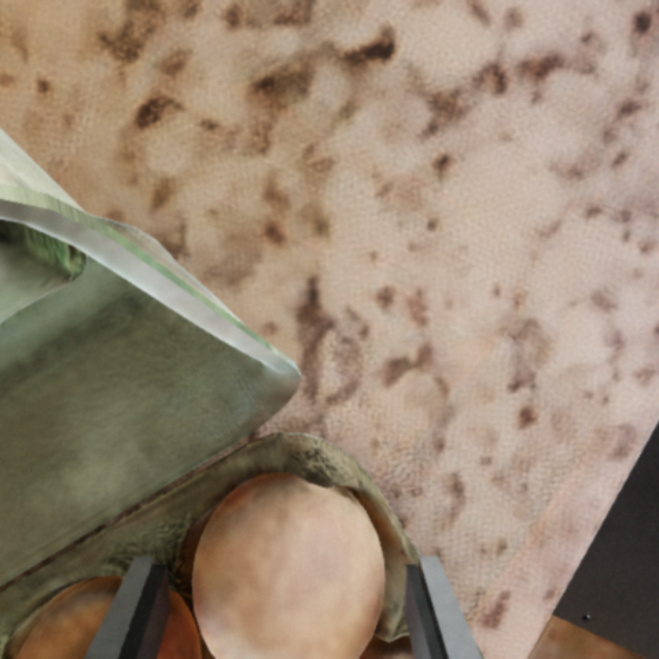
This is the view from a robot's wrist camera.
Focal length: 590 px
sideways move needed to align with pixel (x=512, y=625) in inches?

right by 2.6 inches

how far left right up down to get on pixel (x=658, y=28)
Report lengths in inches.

right by 3.8 inches / up by 4.7 inches

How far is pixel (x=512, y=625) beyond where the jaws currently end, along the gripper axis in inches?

1.4 inches

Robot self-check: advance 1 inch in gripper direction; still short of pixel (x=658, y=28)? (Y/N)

Y

